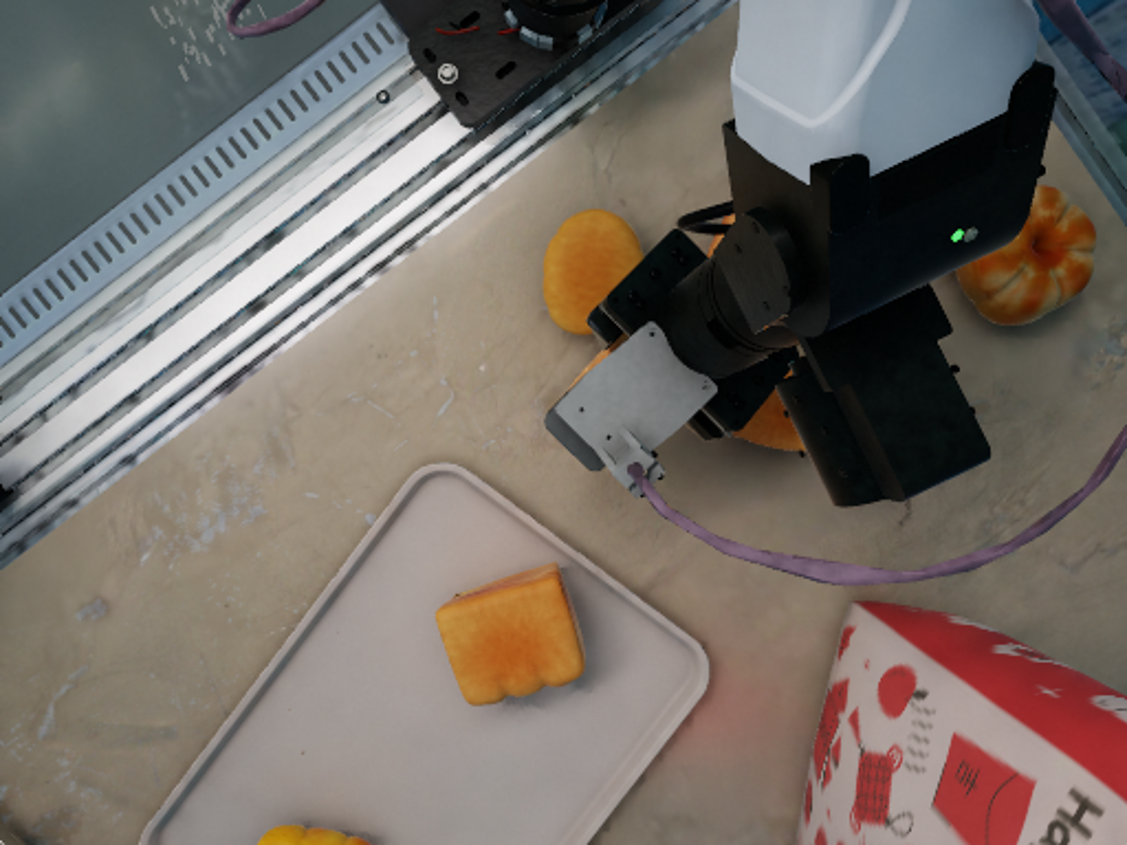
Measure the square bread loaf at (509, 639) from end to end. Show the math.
Real size ≈ 8.8 cm
Edges: (449, 660), (576, 617)
Size in the image = √((576 − 449)² + (660 − 617)²) = 134 px
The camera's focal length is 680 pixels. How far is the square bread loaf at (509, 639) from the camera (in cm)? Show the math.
Distance = focal length × real size / size in the image = 680 × 8.8 / 134 = 44.7 cm
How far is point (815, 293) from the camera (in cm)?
20.5
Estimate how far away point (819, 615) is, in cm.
50.6
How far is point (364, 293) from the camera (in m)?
0.486
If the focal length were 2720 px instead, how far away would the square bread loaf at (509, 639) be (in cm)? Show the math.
Distance = focal length × real size / size in the image = 2720 × 8.8 / 134 = 178.6 cm
